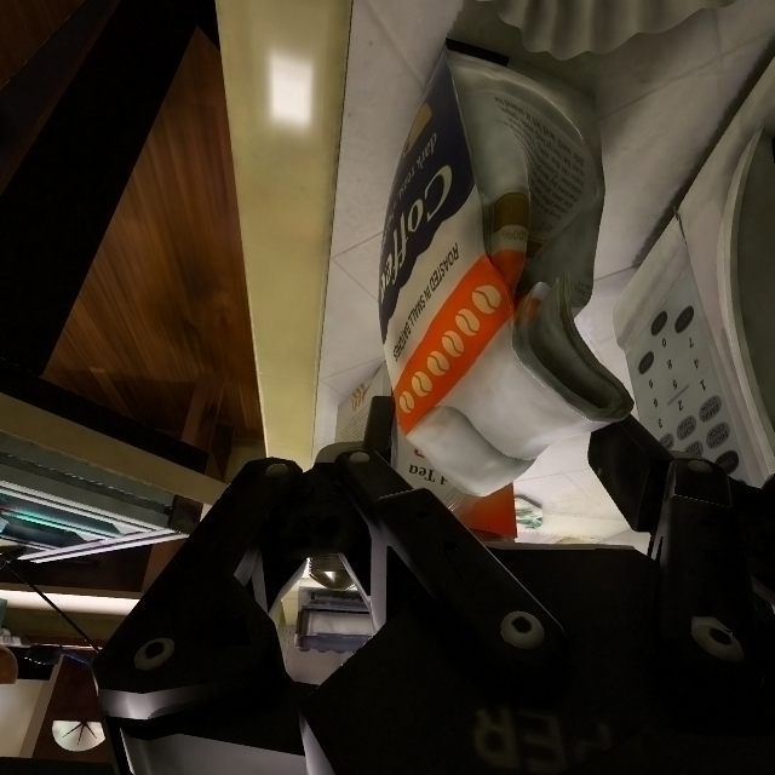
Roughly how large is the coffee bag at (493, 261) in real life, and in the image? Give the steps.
True span ≈ 17.8 cm
Edge pixels: (467, 43), (520, 474)
Span in the image = sqrt((520 - 467)^2 + (474 - 43)^2) = 434 px
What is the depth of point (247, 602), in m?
0.08
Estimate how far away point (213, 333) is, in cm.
199.3
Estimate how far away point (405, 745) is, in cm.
6.0
